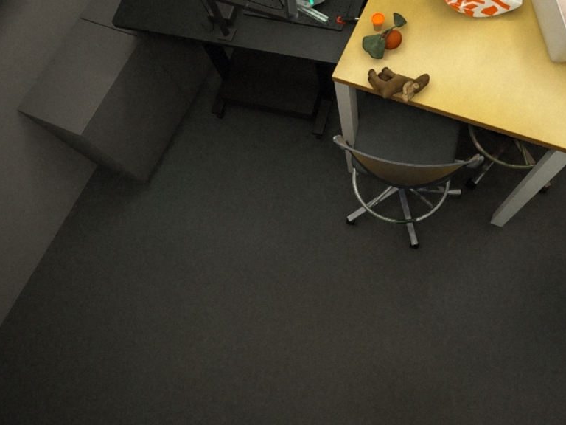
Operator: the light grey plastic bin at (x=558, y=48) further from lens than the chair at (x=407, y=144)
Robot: No.
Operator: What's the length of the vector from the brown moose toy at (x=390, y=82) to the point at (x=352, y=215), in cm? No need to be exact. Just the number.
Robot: 100
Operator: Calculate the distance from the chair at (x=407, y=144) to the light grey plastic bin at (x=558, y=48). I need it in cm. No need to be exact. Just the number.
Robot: 62
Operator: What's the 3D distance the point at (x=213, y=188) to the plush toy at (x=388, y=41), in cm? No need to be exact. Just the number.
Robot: 149
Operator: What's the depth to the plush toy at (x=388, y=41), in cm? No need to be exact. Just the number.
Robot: 164
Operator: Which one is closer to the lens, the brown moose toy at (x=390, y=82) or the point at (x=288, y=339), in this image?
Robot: brown moose toy at (x=390, y=82)
